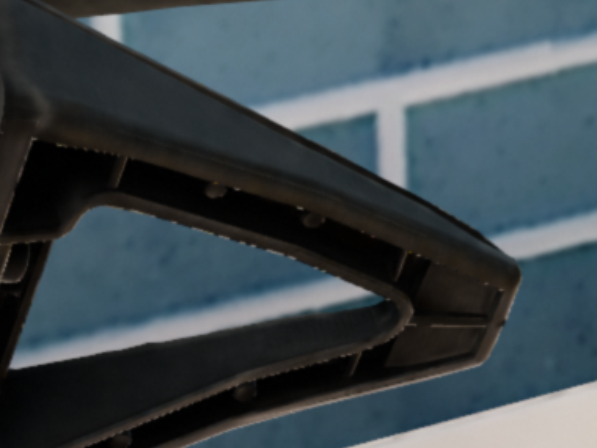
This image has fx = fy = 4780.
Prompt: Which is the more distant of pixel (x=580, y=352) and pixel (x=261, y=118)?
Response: pixel (x=580, y=352)

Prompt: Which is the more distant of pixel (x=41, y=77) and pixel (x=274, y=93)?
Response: pixel (x=274, y=93)

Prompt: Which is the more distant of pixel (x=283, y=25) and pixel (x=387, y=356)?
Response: pixel (x=283, y=25)

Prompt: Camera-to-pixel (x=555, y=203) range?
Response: Around 1004 millimetres.

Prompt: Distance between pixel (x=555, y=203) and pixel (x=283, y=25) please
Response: Estimated: 82 millimetres.

